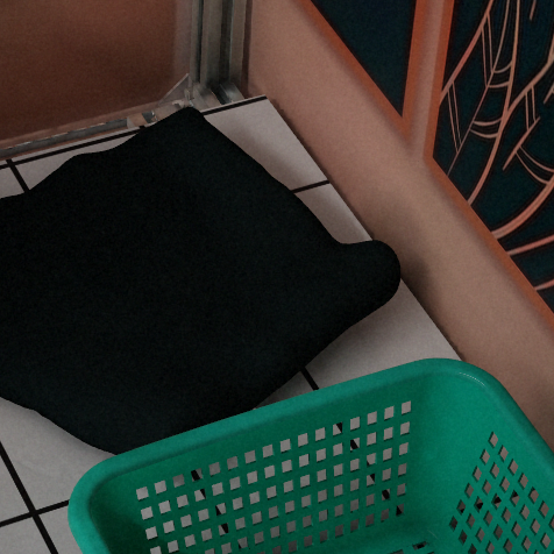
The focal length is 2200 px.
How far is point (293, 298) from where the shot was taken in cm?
137.6

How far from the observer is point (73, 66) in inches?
63.57

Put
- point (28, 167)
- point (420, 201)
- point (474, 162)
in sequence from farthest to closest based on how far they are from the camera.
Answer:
point (28, 167)
point (420, 201)
point (474, 162)

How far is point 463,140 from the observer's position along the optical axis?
4.402 feet

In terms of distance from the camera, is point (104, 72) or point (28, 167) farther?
point (104, 72)

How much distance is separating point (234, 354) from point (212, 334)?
0.081 feet

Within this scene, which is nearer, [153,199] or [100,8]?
[153,199]

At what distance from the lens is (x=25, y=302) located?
1395mm

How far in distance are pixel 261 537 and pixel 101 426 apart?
120mm

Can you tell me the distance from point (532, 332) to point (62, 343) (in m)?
0.29

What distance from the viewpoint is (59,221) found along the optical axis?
4.716ft

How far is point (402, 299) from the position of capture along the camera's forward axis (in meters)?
1.45

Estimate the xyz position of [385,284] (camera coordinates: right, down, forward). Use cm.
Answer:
(6.9, 0.5, 139.5)

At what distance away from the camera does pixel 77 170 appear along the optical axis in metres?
1.46

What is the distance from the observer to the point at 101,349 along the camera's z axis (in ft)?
4.48

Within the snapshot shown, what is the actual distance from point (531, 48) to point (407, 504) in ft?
0.91

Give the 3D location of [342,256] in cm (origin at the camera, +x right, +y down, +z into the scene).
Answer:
(4.2, -1.3, 140.2)
